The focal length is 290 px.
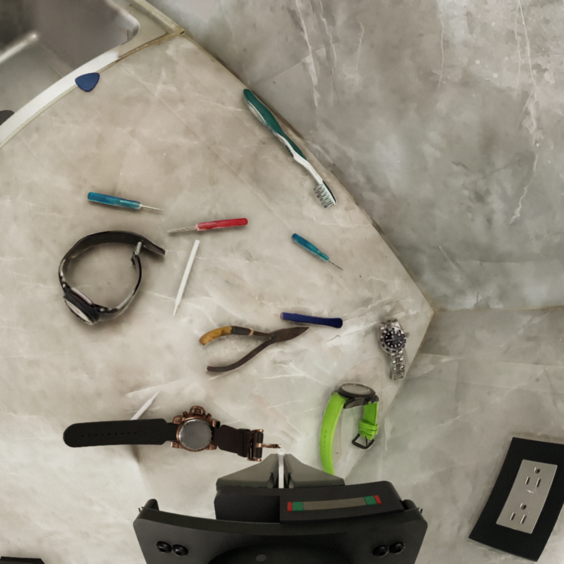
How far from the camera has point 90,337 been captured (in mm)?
222

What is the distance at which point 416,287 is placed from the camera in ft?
1.418

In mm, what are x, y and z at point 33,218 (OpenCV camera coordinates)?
(-232, -59, 200)

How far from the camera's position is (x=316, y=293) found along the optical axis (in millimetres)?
339

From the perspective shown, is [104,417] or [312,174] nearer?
[104,417]

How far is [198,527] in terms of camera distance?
2.70 inches

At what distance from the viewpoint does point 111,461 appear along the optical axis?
21.4 cm

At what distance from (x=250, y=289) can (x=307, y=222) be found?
10.7 cm

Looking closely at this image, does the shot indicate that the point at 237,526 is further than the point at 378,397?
No

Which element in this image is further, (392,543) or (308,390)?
(308,390)

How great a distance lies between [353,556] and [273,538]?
0.030 metres

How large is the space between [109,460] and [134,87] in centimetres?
39.3

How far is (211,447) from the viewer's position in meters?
0.252

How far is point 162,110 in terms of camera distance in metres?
0.266

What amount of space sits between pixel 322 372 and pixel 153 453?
20.9 centimetres

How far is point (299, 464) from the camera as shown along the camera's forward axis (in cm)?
13.0

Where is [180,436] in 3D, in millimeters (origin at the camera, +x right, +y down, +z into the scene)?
(-96, 145, 238)
